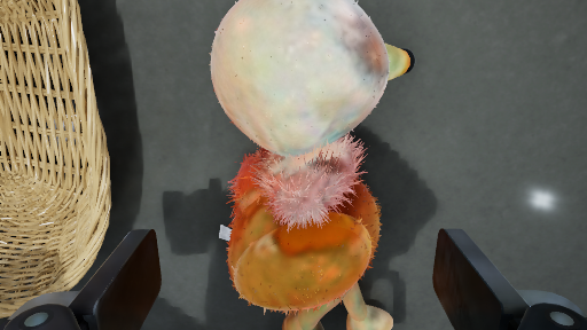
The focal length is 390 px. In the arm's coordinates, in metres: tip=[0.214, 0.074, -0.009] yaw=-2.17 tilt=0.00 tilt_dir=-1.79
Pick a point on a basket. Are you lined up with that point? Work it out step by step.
Basket: at (73, 249)
Going straight down, the gripper lands at: (295, 194)
Gap right in the picture ≈ -0.130 m
Gap up in the picture ≈ -0.055 m
Picture right, in the arm's axes = (cos(yaw), sin(yaw)) = (cos(-2.17), sin(-2.17)) = (-0.564, -0.826)
Picture up, in the arm's axes = (-sin(yaw), cos(yaw)) = (0.826, -0.564)
Move = gap right · picture right + gap up · picture up = -0.130 · (-0.564, -0.826) + (-0.055) · (0.826, -0.564) = (0.028, 0.138) m
New position = tip + move = (0.214, 0.074) + (0.028, 0.138) = (0.242, 0.212) m
Distance to move = √(0.028² + 0.138²) = 0.141 m
Lined up (within 0.02 m)? 0.141 ≥ 0.02, so no
